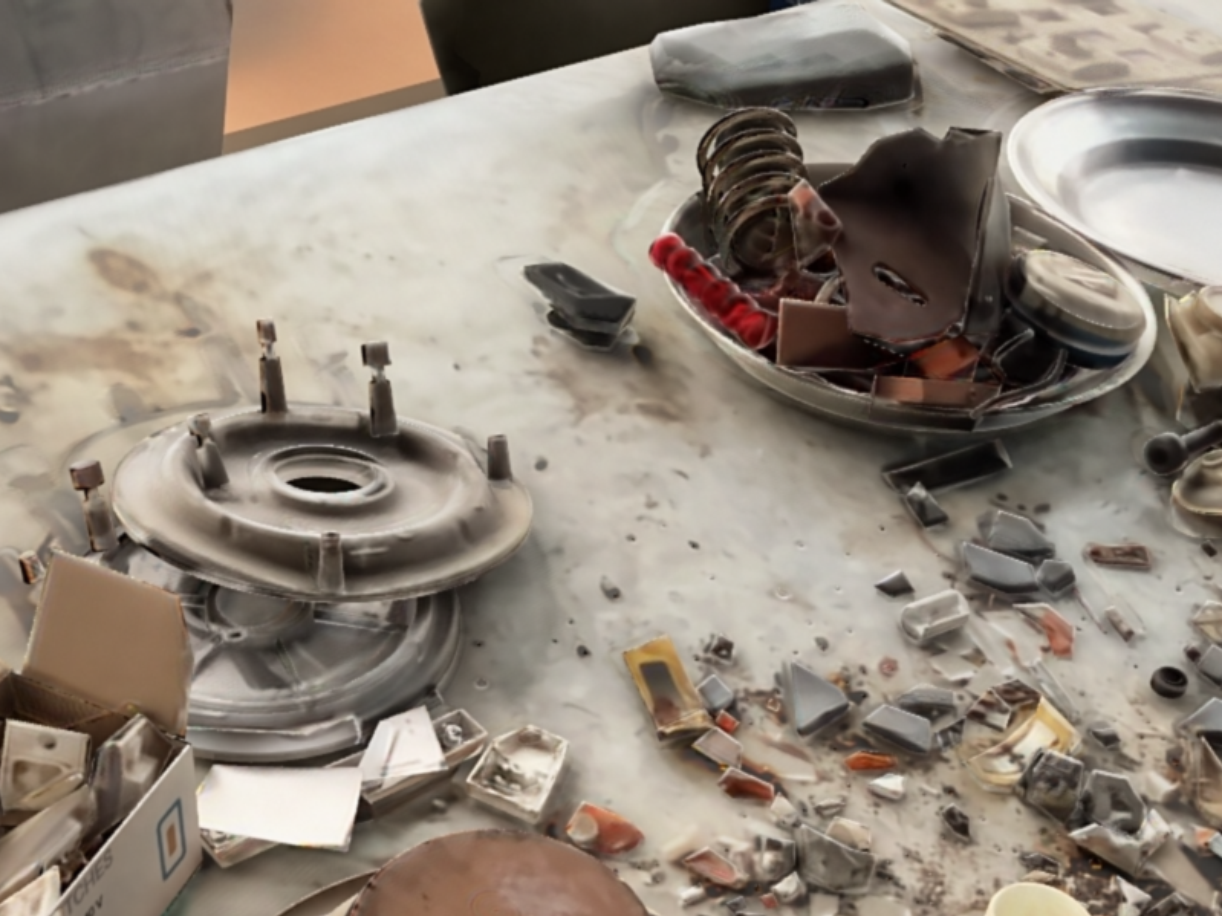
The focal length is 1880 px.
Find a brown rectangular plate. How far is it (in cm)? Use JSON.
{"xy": [802, 344], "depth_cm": 83.3}
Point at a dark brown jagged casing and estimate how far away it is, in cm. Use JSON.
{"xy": [939, 194], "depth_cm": 87.9}
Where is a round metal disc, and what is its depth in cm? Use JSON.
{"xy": [455, 514], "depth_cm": 73.8}
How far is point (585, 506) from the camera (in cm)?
80.3
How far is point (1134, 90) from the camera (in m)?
1.108
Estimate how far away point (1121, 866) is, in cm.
65.9
